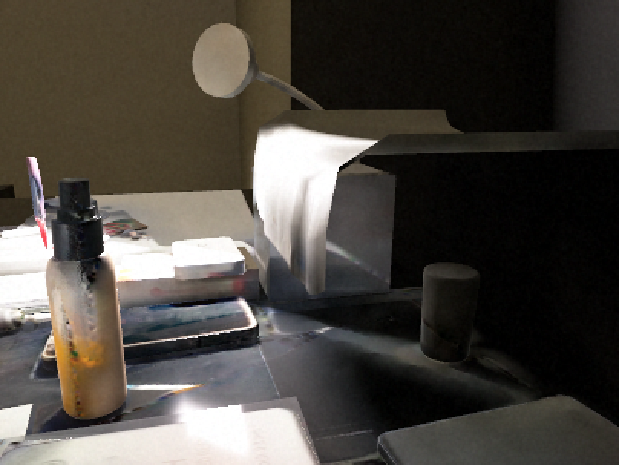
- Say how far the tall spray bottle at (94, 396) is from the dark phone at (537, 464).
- 25.8 centimetres
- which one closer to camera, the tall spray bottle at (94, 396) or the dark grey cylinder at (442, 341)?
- the tall spray bottle
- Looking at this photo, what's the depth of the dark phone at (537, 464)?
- 25.4 centimetres
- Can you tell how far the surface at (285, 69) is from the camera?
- 123.3 centimetres
